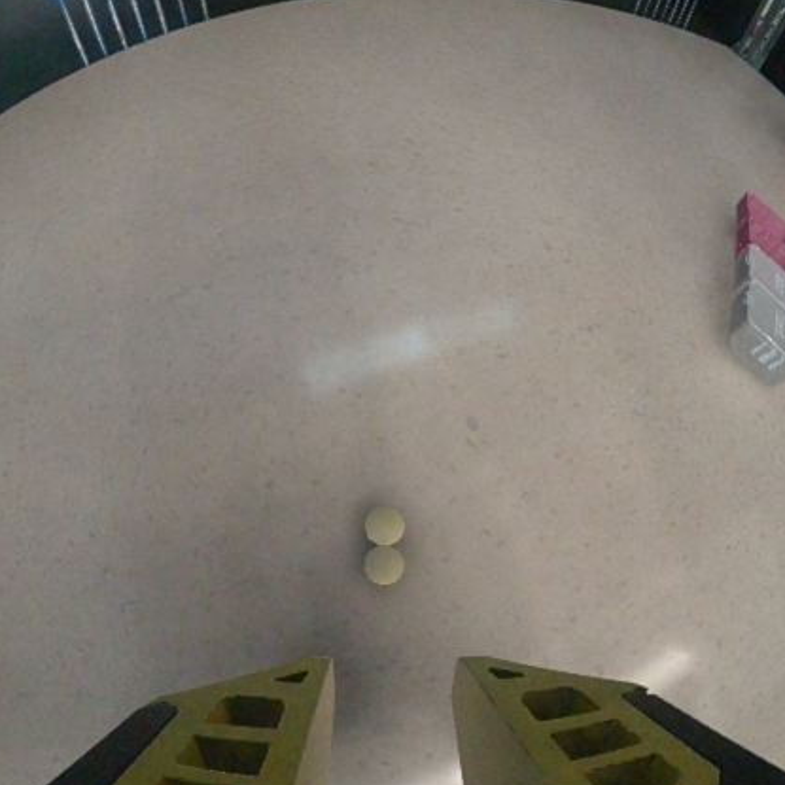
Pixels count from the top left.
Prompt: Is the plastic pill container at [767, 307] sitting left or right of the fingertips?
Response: right

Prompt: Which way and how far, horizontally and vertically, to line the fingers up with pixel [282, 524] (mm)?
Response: 29 millimetres left, then 14 millimetres up

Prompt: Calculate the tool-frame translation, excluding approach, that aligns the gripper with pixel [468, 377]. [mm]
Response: 28 millimetres right, then 54 millimetres up

